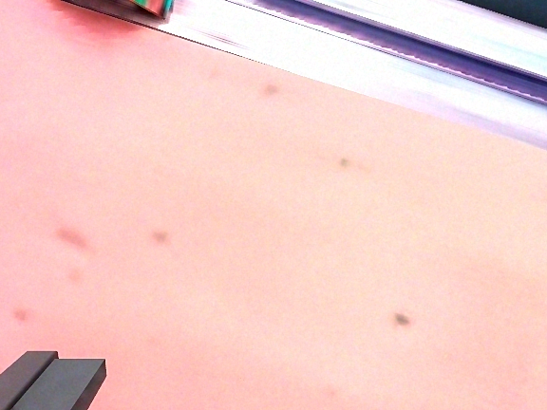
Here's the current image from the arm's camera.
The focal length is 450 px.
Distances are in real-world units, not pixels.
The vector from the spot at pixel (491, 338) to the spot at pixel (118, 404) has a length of 0.118 m.
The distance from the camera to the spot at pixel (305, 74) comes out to 0.144 m.
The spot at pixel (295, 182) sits 0.143 m from the camera.
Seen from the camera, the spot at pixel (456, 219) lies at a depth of 0.142 m.
